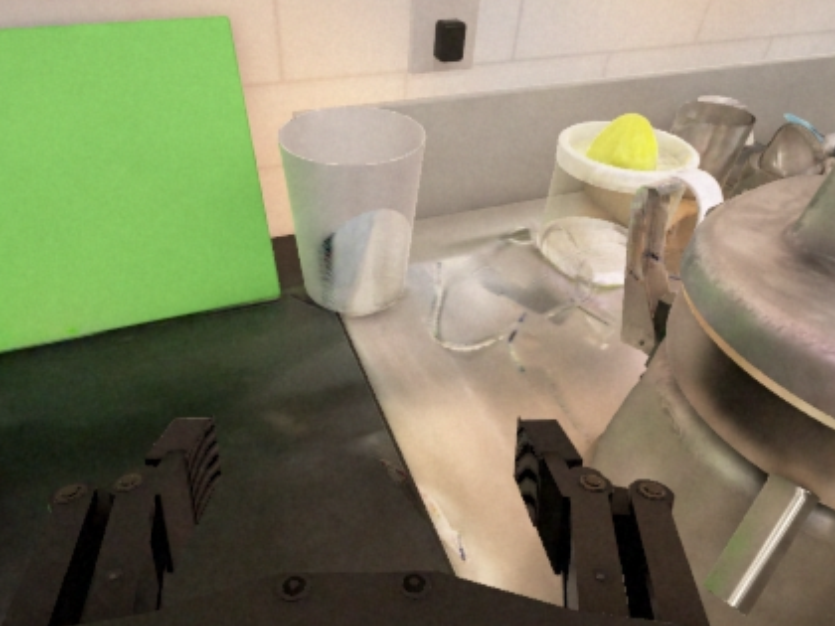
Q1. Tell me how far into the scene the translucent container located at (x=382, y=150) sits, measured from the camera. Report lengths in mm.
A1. approximately 604 mm

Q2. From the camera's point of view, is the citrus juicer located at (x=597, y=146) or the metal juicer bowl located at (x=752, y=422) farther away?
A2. the citrus juicer

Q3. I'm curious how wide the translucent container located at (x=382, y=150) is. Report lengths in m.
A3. approximately 0.128 m

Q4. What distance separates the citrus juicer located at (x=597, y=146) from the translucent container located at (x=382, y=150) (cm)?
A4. approximately 25.1 cm

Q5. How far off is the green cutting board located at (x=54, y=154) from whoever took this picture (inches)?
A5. approximately 20.4 in

